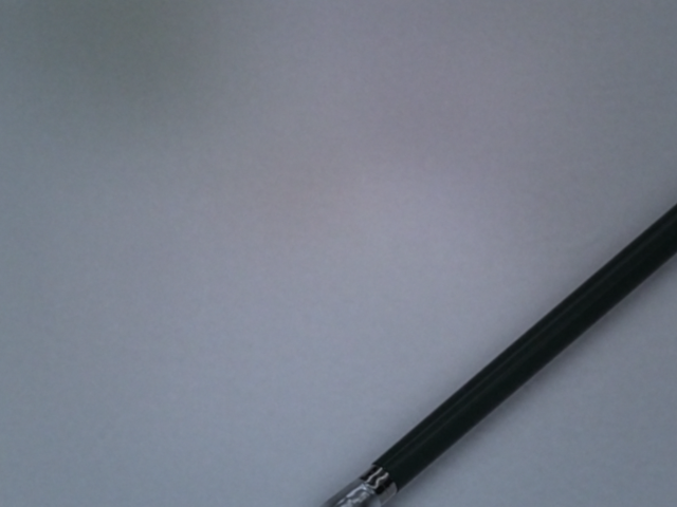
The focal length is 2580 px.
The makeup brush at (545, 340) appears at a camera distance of 48.1 centimetres.
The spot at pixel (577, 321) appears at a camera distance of 48.4 centimetres.
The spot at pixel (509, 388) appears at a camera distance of 47.7 centimetres.
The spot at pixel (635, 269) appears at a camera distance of 49.1 centimetres.
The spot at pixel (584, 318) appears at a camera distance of 48.5 centimetres.
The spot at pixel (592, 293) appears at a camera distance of 48.7 centimetres.
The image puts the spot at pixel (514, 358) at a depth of 47.8 centimetres.
